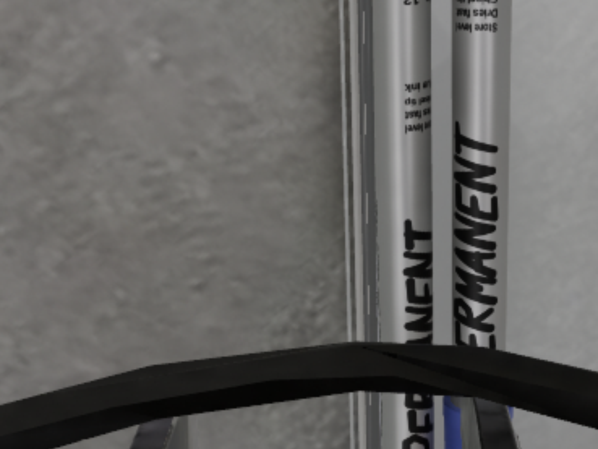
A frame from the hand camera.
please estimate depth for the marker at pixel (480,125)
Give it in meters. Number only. 0.222
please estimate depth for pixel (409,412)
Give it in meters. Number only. 0.244
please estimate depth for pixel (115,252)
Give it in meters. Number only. 0.255
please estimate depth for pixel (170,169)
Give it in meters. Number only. 0.248
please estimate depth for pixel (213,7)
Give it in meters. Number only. 0.236
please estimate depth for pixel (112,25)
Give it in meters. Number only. 0.237
